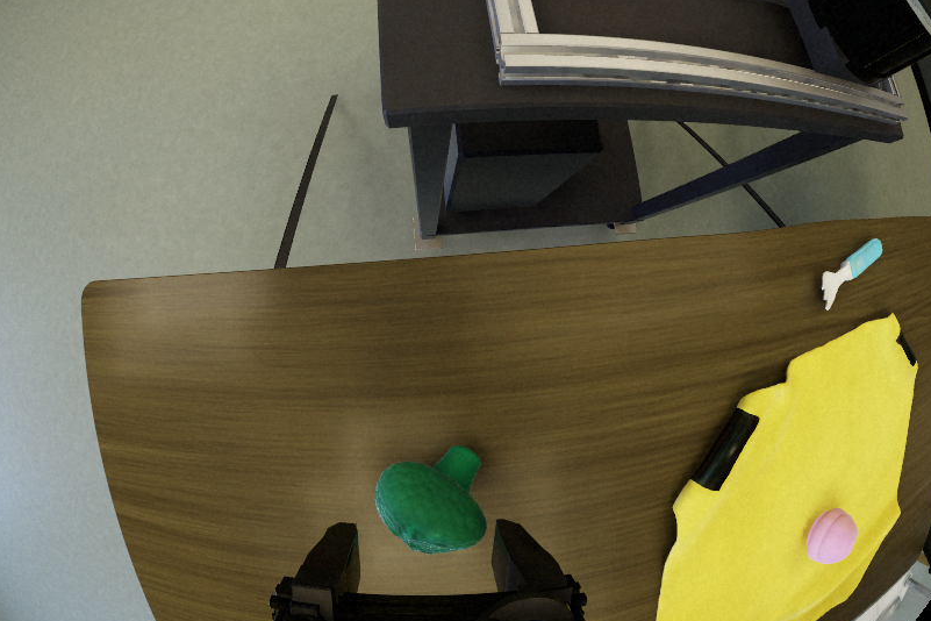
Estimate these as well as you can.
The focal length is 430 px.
Find which of point (159, 480) and the toy fork is closer to the robot's fingertips.
Point (159, 480).

How far am I from the yellow cloth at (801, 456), measured at the fingertips?
9.9 in.

Which way should the end effector shift to line up with the pink ball, left or right?
Right.

How far do the arm's fingertips sit from point (645, 598)?
6.6 in.

